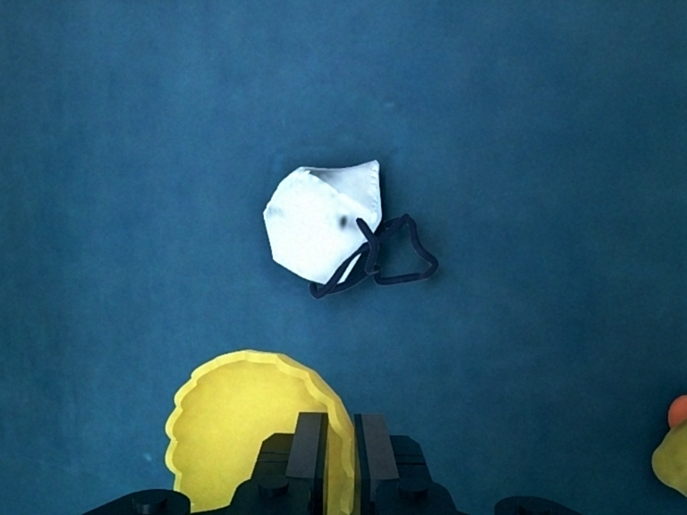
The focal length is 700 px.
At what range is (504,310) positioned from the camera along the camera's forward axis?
0.250 metres

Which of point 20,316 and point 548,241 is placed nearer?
point 548,241

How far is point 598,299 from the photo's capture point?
0.782 feet

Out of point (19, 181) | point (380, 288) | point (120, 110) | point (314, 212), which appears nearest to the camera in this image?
point (314, 212)

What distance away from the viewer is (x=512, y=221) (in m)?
0.246

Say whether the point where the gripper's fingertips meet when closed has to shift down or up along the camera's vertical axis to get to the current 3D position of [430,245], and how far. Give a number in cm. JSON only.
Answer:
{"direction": "up", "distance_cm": 5.0}

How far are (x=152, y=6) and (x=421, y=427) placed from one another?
20.0 cm

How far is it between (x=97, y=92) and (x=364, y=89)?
0.399 ft

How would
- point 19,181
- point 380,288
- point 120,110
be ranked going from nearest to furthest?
point 380,288
point 120,110
point 19,181

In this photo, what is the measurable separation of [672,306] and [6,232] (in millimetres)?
283

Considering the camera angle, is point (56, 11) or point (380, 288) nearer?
point (380, 288)

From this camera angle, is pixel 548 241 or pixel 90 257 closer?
pixel 548 241

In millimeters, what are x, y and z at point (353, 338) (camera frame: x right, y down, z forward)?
(4, 31, 271)

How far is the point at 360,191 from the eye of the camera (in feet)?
0.789

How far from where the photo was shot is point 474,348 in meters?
0.255

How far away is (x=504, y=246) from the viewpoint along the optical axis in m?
0.248

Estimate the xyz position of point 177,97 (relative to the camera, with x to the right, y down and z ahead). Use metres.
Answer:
(-0.068, -0.066, 0.289)

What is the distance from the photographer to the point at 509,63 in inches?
9.50

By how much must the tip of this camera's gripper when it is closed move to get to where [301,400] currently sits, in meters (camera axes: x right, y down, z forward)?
(-0.009, -0.012, 0.014)

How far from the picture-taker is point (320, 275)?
250 millimetres

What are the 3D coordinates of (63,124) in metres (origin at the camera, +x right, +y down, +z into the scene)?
(-0.123, -0.059, 0.311)

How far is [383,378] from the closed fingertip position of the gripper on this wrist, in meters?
0.119

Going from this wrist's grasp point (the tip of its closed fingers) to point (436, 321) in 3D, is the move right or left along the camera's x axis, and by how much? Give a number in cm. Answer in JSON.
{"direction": "right", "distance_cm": 3.5}

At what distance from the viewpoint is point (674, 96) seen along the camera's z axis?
224mm

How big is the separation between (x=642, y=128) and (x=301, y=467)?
0.167 metres

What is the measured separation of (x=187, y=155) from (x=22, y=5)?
0.351 ft

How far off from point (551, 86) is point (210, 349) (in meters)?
0.168
